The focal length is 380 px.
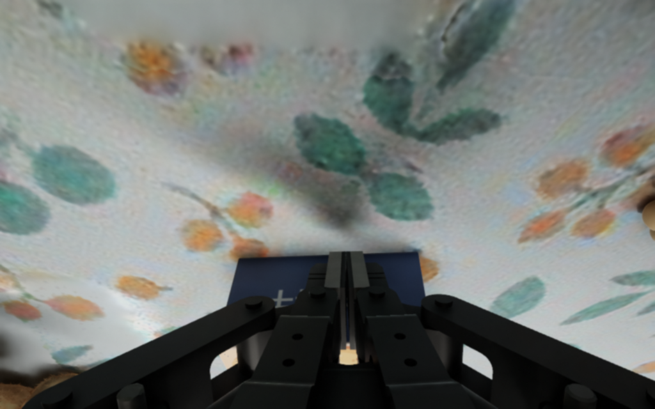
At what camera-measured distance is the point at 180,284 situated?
0.20m

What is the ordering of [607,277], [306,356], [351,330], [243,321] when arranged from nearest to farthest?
[306,356] → [243,321] → [351,330] → [607,277]

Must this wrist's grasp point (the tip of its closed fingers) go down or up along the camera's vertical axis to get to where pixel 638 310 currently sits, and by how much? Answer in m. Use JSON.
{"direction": "down", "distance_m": 0.034}

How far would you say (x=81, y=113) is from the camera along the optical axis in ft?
0.43

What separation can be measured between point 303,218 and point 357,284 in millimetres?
56

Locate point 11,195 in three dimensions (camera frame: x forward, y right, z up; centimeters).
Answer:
(15.8, -13.1, 0.4)

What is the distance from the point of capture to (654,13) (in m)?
0.11

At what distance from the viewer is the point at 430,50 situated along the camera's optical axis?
11.8 cm

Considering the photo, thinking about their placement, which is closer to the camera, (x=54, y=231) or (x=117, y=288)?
(x=54, y=231)

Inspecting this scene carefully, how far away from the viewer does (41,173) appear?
150 mm

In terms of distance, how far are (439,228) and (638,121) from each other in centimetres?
8.2

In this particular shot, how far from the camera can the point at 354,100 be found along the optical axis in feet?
0.42

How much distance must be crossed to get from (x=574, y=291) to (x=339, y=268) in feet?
0.52

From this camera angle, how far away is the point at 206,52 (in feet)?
0.39

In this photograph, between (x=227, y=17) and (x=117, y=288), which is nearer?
(x=227, y=17)

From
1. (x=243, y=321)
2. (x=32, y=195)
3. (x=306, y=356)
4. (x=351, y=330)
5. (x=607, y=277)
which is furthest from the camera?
(x=607, y=277)

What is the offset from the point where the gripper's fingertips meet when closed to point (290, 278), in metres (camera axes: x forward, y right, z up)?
(0.027, -0.025, -0.005)

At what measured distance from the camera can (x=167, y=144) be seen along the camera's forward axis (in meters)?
0.14

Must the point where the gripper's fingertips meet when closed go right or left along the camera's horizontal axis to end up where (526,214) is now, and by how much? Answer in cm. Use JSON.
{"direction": "right", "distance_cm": 8.1}

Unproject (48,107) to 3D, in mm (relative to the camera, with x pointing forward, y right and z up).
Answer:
(130, -95, 33)

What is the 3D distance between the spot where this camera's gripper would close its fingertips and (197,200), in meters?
0.07

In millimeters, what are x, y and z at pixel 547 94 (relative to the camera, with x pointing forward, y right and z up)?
(129, 74, 37)

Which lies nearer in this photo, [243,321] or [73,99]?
[243,321]

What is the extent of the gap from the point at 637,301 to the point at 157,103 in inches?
10.75

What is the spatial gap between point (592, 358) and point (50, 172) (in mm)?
185

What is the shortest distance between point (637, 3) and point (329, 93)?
9.3 centimetres

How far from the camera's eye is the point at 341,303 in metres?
0.12
